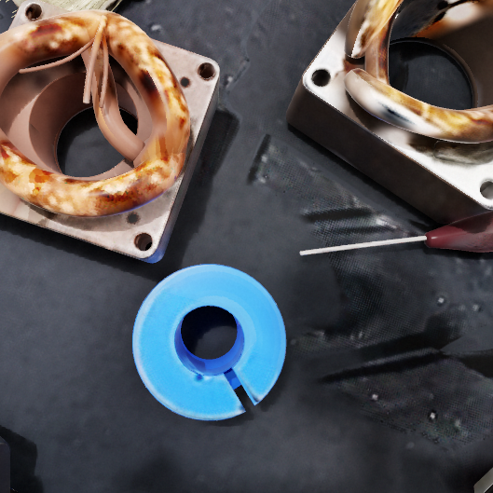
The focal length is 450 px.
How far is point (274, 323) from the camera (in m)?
0.148
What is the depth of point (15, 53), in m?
0.142
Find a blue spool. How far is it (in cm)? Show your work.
Position in the image: (258, 374)
Edge pixels: (209, 263), (209, 421)
Span in pixels = 421 - 263 = 158 px
Physical span ≈ 5.0 cm
Depth = focal length × physical span / span in pixels = 450 × 5.0 / 158 = 14.2 cm
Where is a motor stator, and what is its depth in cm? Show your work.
Position in the image: (18, 172)
Edge pixels: (44, 228), (116, 13)
Span in pixels = √((116 - 44)² + (228 - 13)²) = 227 px
Physical span ≈ 7.4 cm
Depth = focal length × physical span / span in pixels = 450 × 7.4 / 227 = 14.7 cm
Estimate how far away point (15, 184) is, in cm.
13.9
